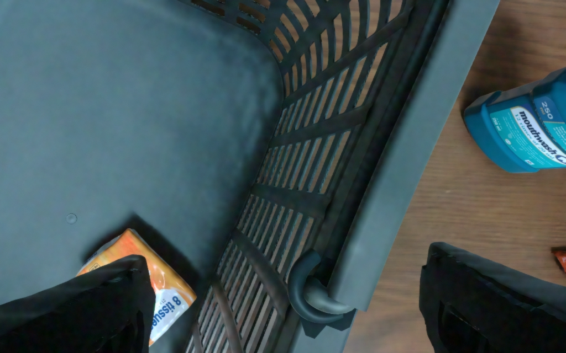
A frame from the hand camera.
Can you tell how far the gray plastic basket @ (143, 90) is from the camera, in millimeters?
387
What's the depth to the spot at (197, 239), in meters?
0.390
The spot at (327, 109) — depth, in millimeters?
244
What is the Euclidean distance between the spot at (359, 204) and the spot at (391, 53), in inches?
2.3
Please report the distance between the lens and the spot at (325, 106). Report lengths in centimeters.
24.9
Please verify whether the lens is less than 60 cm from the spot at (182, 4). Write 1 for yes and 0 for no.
1
